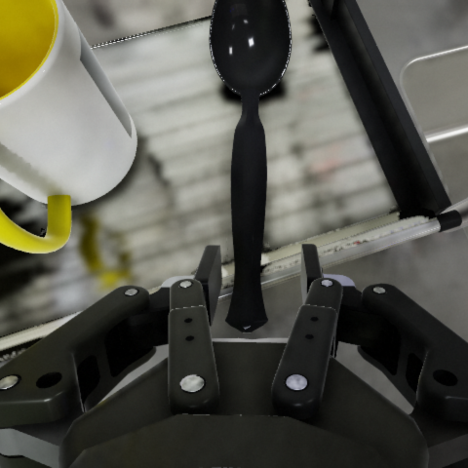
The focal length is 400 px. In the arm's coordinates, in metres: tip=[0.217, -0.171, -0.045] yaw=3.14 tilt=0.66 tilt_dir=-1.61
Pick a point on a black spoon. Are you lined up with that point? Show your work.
Black spoon: pixel (240, 55)
Where the gripper would land if lowered straight down: (261, 274)
Gap right in the image ≈ -0.015 m
Gap up in the image ≈ 0.155 m
Image right, in the arm's axes = (cos(yaw), sin(yaw)) = (cos(3.14), sin(3.14)) = (-1.000, 0.002)
Image up, in the arm's axes = (-sin(yaw), cos(yaw)) = (-0.002, -1.000)
Move = gap right × image right + gap up × image up = -0.015 × (-1.000, 0.002) + 0.155 × (-0.002, -1.000) = (0.015, -0.155) m
Goal = tip + move = (0.217, -0.171) + (0.015, -0.155) = (0.232, -0.326) m
Length of the move = √(0.015² + (-0.155)²) = 0.156 m
Lined up (within 0.02 m)? 0.156 ≥ 0.02, so no
